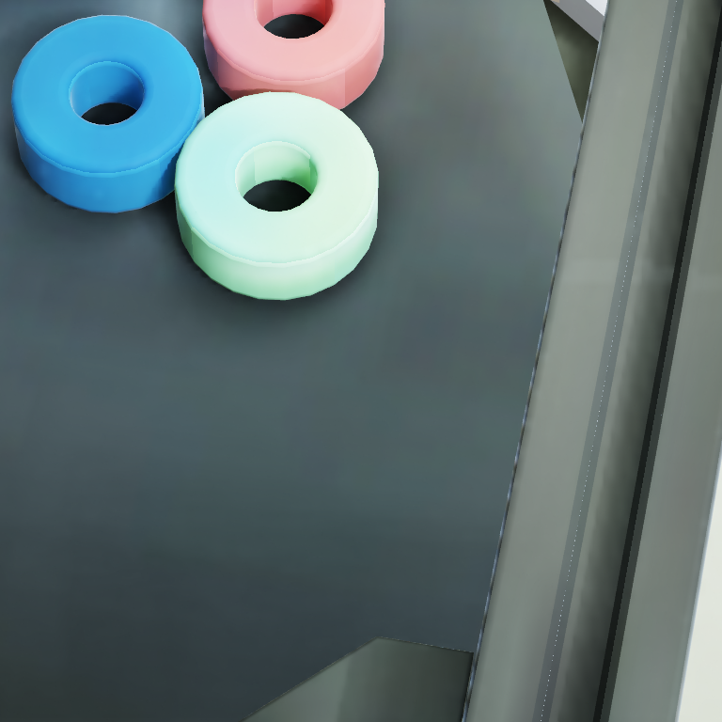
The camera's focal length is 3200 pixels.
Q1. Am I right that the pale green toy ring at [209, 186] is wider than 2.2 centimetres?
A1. Yes

